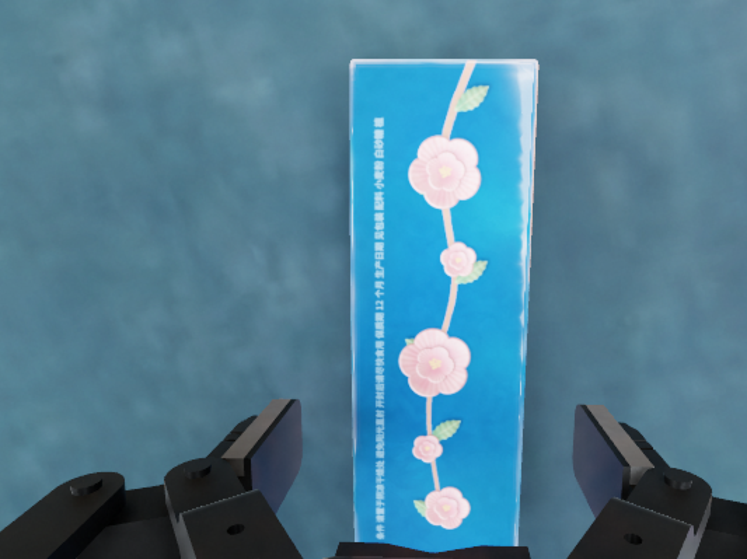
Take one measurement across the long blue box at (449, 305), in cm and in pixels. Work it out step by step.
True size ~ 5.0 cm
Edge pixels: (350, 305), (528, 305)
Size in the image = 528 - 350 = 178 px
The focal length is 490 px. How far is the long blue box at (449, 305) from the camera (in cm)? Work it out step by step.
Distance from the camera = focal length * true size / size in the image = 490 * 5.0 / 178 = 13.8 cm
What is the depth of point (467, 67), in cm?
12.9
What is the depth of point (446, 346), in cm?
14.1
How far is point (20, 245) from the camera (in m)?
0.19
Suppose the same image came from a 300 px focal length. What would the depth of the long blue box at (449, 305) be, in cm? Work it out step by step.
Distance from the camera = focal length * true size / size in the image = 300 * 5.0 / 178 = 8.4 cm
